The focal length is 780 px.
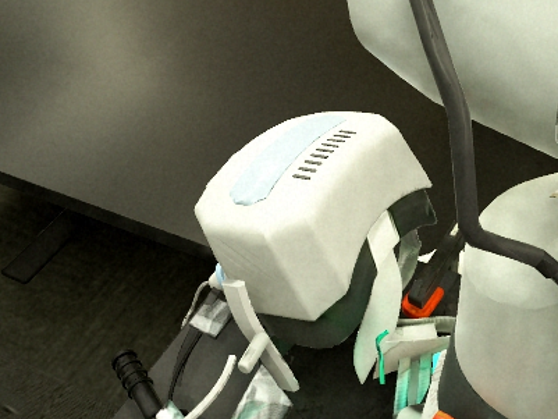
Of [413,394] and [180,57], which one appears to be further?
[180,57]

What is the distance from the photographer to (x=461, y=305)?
0.40m

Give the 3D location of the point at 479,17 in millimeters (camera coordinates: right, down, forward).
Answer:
(72, -69, 280)

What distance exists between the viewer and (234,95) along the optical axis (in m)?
1.23

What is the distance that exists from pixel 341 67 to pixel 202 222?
2.631 ft

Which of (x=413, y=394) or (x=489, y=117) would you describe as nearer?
(x=489, y=117)

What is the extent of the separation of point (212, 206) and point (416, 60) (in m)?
0.23

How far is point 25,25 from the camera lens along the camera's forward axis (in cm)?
144.9

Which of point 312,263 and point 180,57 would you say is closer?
point 312,263

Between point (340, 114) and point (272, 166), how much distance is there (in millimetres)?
91

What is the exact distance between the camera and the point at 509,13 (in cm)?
27.1

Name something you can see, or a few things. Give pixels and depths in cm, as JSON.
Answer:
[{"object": "white rounded housing", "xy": [319, 192], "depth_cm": 48.9}]

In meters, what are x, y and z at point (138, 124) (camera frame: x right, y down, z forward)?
(-0.214, -0.130, 1.196)

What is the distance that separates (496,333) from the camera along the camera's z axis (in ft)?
1.21

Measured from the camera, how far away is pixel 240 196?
0.50m

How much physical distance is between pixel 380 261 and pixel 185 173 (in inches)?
23.79

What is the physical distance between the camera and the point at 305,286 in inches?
19.53

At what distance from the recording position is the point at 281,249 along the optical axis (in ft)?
1.58
